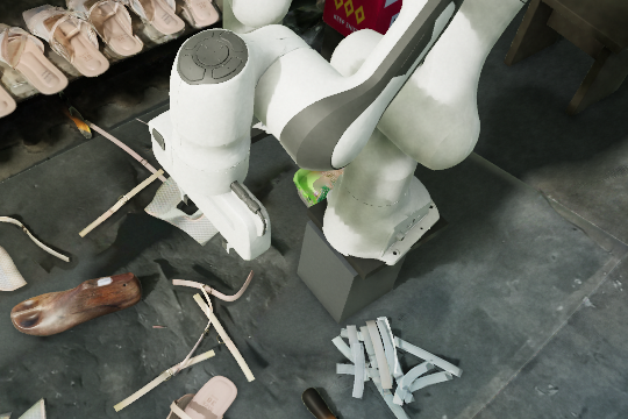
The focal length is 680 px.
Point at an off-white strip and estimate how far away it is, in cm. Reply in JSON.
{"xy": [369, 341], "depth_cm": 134.5}
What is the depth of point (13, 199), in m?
1.506
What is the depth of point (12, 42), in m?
1.479
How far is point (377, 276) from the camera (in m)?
1.295
